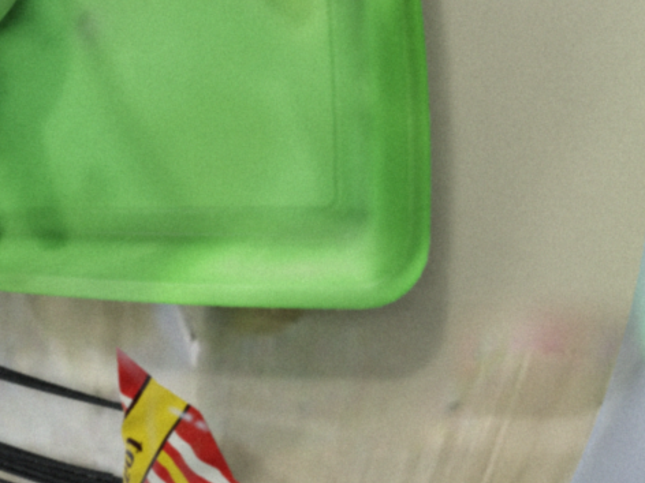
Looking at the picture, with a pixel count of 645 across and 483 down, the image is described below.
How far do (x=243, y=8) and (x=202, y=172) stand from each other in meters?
0.09

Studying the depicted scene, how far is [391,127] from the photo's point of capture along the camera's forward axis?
0.681ft

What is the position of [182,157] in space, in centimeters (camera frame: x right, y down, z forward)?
(-7.0, -4.3, 24.1)

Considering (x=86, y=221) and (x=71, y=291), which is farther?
(x=86, y=221)

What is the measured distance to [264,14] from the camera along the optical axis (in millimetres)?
231

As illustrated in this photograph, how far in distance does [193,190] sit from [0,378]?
0.18 meters

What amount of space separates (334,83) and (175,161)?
0.09 m

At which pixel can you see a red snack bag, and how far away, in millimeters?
[171,476], 142 millimeters

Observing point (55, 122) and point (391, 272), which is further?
point (55, 122)

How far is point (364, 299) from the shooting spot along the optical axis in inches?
7.84

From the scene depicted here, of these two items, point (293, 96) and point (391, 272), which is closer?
point (391, 272)

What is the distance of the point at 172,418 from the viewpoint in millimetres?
158

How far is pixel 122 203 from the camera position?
24.4cm

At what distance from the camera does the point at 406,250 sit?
197 mm

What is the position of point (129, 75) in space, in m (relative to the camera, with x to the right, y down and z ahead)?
(-0.099, -0.088, 0.235)

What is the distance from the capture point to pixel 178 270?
210 millimetres

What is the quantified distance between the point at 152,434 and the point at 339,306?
0.289 feet

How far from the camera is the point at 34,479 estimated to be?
26.7cm
